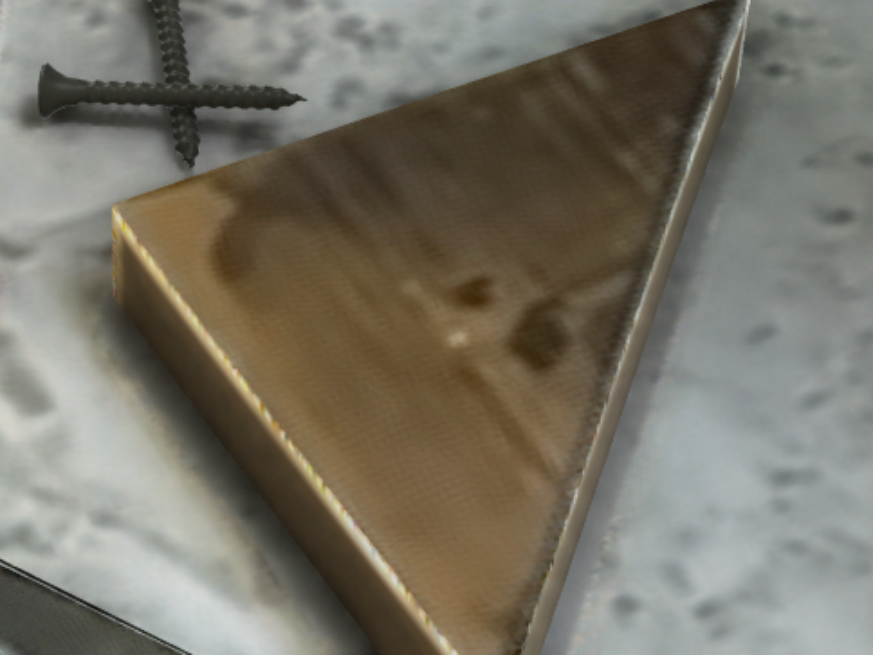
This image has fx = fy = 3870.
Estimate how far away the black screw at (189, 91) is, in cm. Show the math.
Physical size ~ 3.5 cm
Opposite edges: (38, 91), (286, 91)
Size in pixels = 286 - 38 = 248 px
Distance = focal length * physical size / size in pixels = 3870 * 3.5 / 248 = 54.6 cm
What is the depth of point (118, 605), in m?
0.487
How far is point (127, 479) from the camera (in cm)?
50.3
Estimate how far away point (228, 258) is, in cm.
50.7
